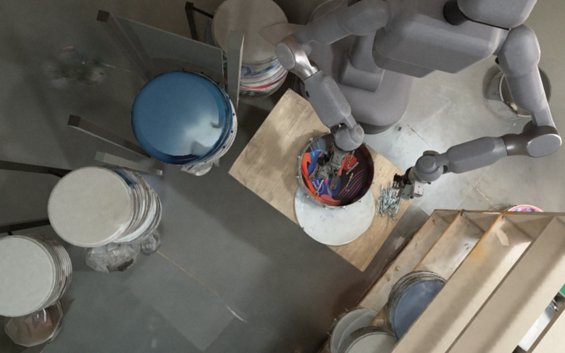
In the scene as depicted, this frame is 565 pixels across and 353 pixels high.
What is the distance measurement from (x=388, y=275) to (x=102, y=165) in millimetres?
1467

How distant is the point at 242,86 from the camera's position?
2003 millimetres

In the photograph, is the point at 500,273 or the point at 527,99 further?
the point at 500,273

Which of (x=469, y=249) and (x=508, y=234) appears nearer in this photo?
(x=508, y=234)

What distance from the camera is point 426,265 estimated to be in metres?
2.042

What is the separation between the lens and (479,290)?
5.790ft

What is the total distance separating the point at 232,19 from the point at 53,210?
99.3cm

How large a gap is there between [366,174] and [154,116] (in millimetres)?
916

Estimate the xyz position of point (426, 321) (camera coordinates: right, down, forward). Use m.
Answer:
(0.564, 0.569, 1.734)

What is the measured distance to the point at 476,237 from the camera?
2.075 meters

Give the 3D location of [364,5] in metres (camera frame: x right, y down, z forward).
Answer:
(0.223, -0.463, 1.201)

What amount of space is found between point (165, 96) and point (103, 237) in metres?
0.576

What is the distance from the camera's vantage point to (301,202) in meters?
1.903

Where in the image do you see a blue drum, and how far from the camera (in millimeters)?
(190, 122), 1675 millimeters

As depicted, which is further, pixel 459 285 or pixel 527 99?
pixel 459 285

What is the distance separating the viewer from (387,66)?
4.960ft

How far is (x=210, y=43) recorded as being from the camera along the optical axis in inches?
73.54

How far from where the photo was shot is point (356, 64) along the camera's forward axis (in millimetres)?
2059

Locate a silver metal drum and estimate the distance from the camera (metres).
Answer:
[332,198], 1.915 metres
